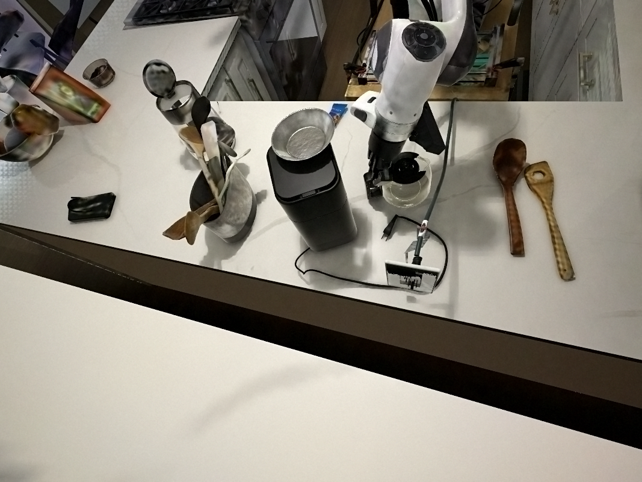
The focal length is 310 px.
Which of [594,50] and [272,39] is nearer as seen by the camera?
[594,50]

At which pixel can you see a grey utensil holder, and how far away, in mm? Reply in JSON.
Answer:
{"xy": [241, 191], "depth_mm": 869}

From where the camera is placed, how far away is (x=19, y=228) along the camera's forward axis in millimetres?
1204

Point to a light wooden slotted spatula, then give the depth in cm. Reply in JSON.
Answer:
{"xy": [545, 194], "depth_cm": 74.6}

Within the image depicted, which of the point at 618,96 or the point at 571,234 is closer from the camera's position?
the point at 571,234

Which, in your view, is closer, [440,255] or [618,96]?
[440,255]

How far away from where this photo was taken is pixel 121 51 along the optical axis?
1521 mm

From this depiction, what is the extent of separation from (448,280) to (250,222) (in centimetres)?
54.8

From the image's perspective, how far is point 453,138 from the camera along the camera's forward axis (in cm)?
87.6

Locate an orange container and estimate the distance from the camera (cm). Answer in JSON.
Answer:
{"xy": [66, 103], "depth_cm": 124.1}

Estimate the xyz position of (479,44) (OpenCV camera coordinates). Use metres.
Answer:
(0.613, -0.760, 1.219)

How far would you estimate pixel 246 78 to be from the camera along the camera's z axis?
1554 mm

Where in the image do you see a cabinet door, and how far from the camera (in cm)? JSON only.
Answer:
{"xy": [541, 28], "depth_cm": 175.3}

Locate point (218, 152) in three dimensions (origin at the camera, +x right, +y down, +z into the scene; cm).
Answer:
(-28.3, -24.3, 85.2)

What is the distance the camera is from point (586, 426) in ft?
4.15

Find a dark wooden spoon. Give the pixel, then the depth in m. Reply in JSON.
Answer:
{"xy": [508, 155], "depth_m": 0.784}

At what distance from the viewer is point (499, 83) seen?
1.15 m

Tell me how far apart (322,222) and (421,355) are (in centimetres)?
110.7

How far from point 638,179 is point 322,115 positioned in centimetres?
72.7

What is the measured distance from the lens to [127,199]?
1.09 meters

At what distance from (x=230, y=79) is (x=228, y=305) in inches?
47.35

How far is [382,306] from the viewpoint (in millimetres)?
761
